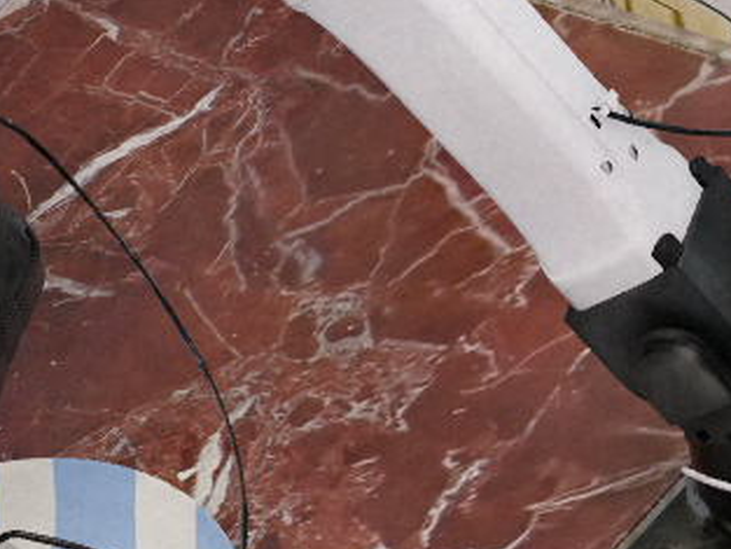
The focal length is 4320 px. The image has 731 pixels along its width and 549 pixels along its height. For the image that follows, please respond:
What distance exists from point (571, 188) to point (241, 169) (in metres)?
0.396

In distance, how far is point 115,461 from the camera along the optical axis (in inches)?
76.26

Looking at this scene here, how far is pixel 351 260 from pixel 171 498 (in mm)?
206

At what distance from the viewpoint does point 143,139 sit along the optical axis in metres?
2.112

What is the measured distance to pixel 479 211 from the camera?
6.653ft

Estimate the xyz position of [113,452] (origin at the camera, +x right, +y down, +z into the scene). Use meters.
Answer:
(-0.113, 0.080, 1.942)

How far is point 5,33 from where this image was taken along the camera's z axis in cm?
219.7

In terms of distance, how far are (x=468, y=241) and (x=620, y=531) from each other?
0.214 meters

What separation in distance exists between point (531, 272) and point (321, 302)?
0.098 metres

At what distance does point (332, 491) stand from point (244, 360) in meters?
0.103

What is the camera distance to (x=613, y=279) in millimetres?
1726

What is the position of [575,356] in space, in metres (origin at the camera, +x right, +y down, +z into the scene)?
(0.094, 0.037, 1.940)

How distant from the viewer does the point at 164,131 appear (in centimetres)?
211.4

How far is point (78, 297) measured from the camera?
6.655 ft

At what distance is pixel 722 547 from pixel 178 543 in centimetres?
23.2

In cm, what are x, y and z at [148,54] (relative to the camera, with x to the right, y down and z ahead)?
(-10.9, -11.0, 216.3)

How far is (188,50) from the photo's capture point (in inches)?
85.08

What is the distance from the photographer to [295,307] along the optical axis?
6.553 ft
